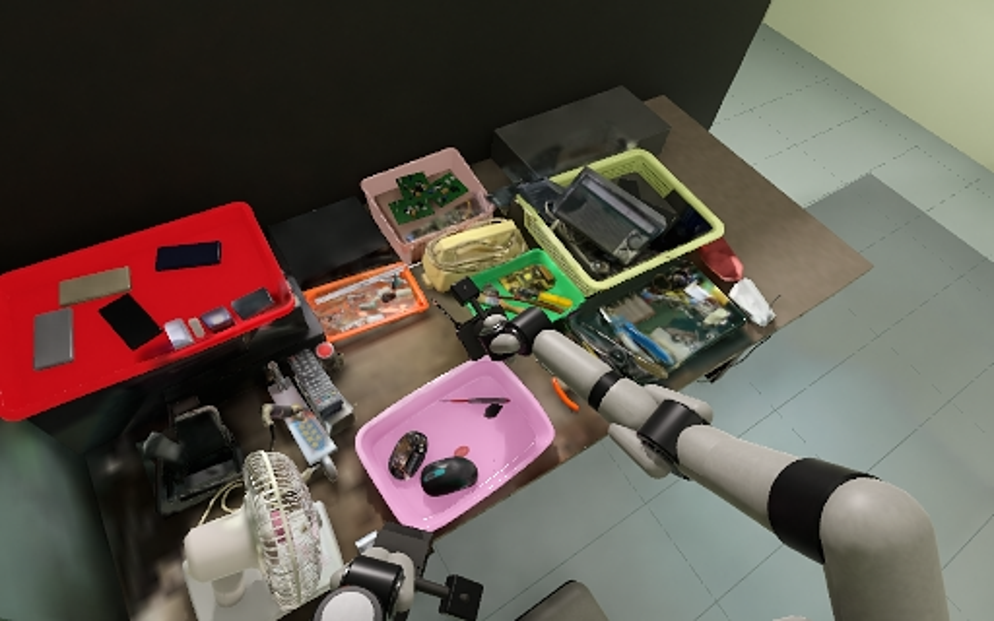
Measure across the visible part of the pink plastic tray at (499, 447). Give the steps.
True size ≈ 31.4 cm
Edge pixels: (380, 490), (529, 391)
Size in the image = √((529 - 380)² + (490 - 391)²) = 179 px
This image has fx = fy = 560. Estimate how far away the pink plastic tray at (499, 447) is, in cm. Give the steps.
Depth = focal length × true size / size in the image = 560 × 31.4 / 179 = 98.2 cm
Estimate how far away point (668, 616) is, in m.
1.512
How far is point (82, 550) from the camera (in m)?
0.822
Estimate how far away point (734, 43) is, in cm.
170.0
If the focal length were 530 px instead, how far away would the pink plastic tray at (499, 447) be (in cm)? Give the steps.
Depth = focal length × true size / size in the image = 530 × 31.4 / 179 = 93.0 cm
